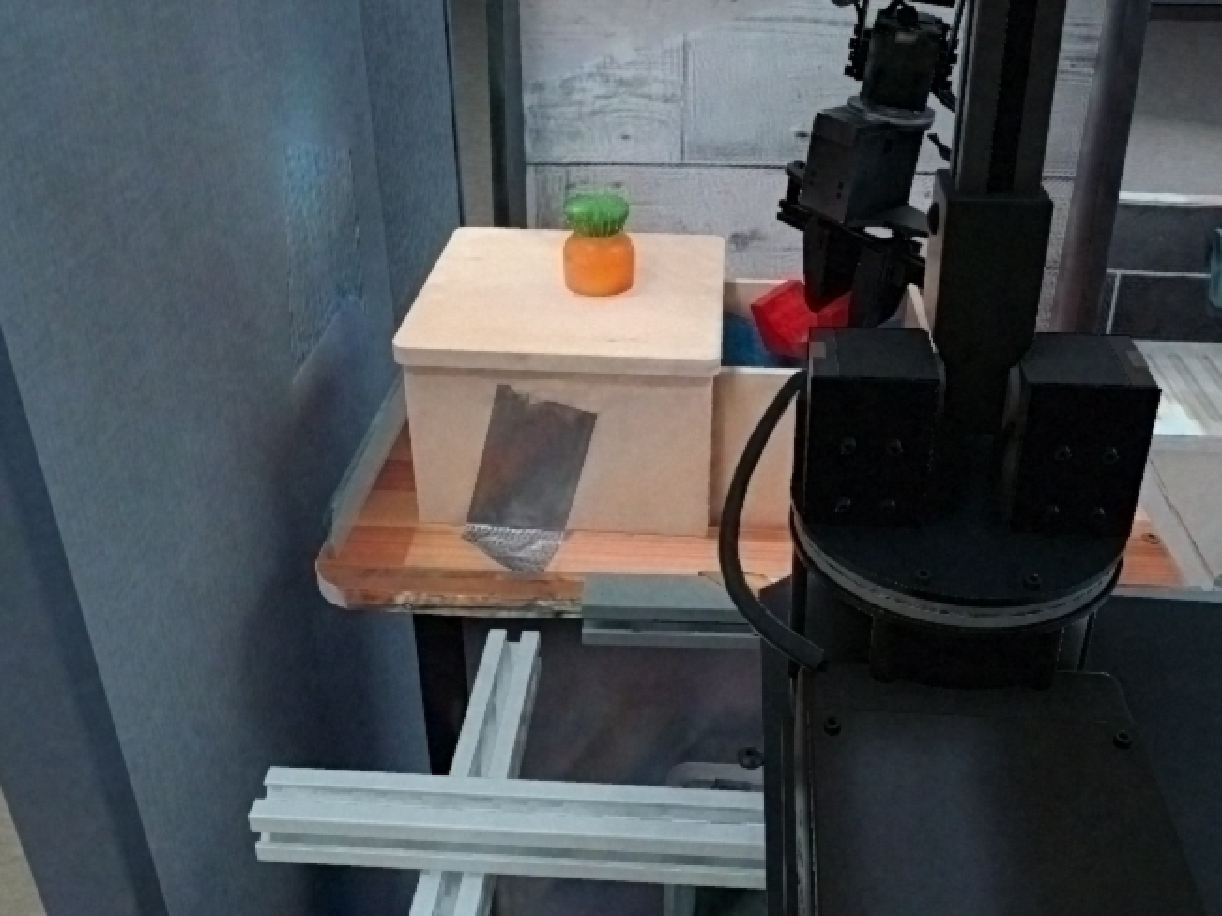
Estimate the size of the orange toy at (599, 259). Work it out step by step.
Actual size ≈ 5.0 cm
Edges: (599, 193), (599, 296)
Apparent size = 296 - 193 = 103 px
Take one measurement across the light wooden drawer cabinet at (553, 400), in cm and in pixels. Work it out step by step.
Actual size ≈ 14.3 cm
Edges: (405, 396), (711, 406)
Apparent size = √((711 - 405)² + (406 - 396)²) = 306 px
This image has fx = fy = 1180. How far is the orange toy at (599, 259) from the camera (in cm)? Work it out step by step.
Distance from the camera = focal length × actual size / apparent size = 1180 × 5.0 / 103 = 57.3 cm
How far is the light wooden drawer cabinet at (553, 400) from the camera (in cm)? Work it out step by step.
Distance from the camera = focal length × actual size / apparent size = 1180 × 14.3 / 306 = 55.1 cm
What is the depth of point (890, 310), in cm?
57.0
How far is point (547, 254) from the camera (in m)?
0.632
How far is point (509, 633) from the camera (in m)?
0.573
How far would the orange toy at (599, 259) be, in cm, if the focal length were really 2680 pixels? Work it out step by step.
Distance from the camera = focal length × actual size / apparent size = 2680 × 5.0 / 103 = 130.1 cm
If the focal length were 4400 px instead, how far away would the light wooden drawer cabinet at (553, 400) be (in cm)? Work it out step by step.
Distance from the camera = focal length × actual size / apparent size = 4400 × 14.3 / 306 = 205.6 cm
